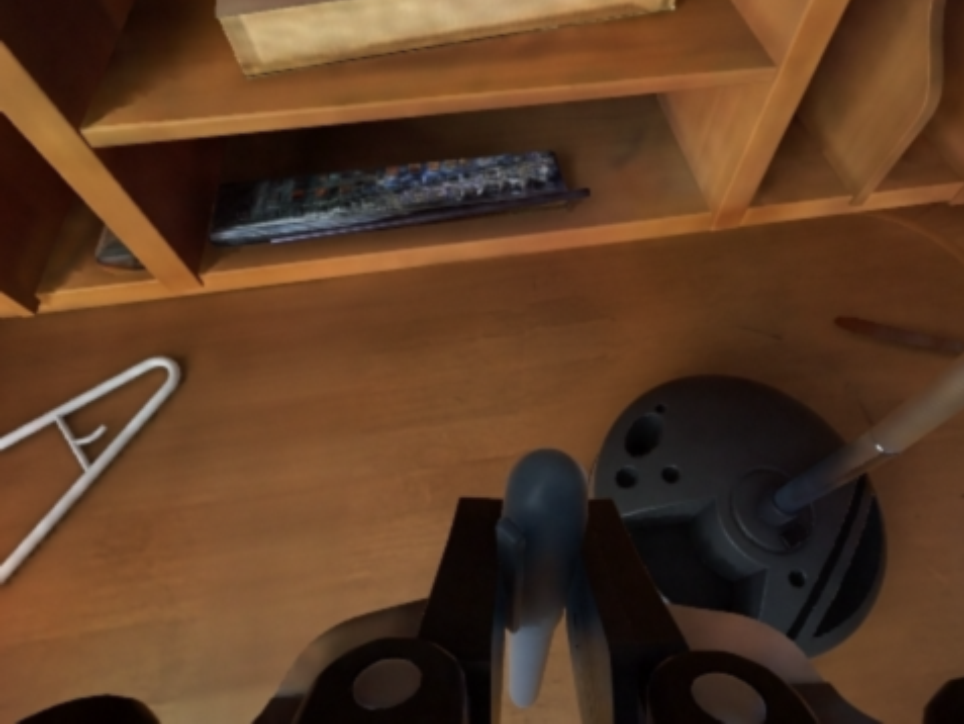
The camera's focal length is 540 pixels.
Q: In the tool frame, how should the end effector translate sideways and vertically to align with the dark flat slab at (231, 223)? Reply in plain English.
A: In the tool frame, pointing the fingers straight at the dark flat slab at (231, 223) calls for a shift of 0.143 m left and 0.073 m up.
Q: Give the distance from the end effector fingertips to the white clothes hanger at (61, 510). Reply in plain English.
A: Distance from the claw tips to the white clothes hanger is estimated at 0.417 m.
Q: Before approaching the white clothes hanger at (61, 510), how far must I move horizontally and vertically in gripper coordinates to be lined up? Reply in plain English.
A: To line the gripper up with the white clothes hanger at (61, 510) in its own frame, it should move 0.305 m left and 0.107 m down.
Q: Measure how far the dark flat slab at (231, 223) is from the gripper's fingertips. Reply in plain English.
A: Distance from the fingertips to the dark flat slab: 0.246 m.
